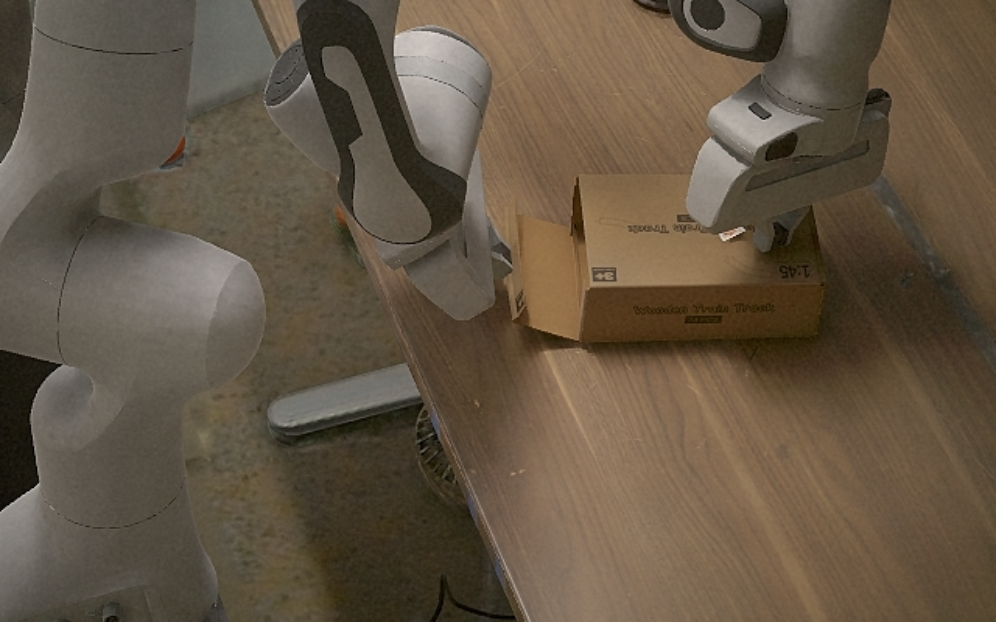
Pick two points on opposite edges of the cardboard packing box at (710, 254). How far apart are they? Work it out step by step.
Real span: about 26.6 cm
Endpoints: (512, 260), (821, 252)
Span in the image = sqrt((821 - 512)^2 + (260 - 252)^2) = 309 px
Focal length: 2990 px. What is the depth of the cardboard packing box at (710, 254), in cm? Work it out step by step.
Distance from the camera = focal length * real span / span in the image = 2990 * 26.6 / 309 = 257.4 cm
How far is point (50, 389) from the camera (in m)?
2.200
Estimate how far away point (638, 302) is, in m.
2.544
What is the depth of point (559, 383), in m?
2.548
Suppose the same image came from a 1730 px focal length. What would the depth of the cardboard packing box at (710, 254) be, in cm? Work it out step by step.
Distance from the camera = focal length * real span / span in the image = 1730 * 26.6 / 309 = 148.9 cm
